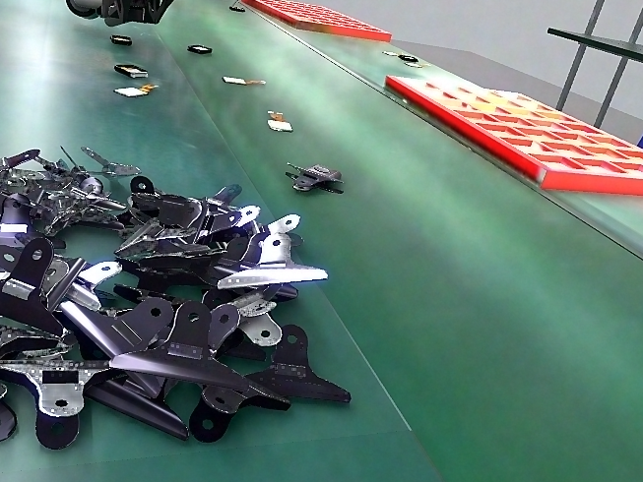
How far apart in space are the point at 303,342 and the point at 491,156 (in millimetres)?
664

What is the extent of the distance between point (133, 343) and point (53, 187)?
0.231 meters

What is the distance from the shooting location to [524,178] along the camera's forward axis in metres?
0.883

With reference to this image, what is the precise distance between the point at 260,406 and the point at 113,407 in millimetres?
79

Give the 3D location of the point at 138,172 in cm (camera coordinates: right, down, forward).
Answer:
(-16.1, -6.0, 53.2)

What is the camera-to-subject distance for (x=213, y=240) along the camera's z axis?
48.8 centimetres

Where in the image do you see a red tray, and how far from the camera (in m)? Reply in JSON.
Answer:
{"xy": [528, 133], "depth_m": 1.078}

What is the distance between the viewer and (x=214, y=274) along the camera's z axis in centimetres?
41.5

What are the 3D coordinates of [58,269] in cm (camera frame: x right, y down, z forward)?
(-15.4, 1.7, 35.1)

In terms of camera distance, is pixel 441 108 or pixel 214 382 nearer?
pixel 214 382

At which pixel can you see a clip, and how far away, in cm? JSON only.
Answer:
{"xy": [30, 283], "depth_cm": 32.9}

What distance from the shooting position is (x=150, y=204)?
510 mm

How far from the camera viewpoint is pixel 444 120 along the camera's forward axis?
1074mm

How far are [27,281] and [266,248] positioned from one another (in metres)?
0.152

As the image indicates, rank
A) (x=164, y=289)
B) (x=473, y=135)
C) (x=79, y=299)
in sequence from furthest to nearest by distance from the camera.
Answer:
(x=473, y=135) → (x=164, y=289) → (x=79, y=299)

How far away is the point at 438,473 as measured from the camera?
330 mm

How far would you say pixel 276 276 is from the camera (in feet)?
1.288

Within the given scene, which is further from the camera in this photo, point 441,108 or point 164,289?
point 441,108

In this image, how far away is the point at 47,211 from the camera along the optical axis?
46.9 centimetres
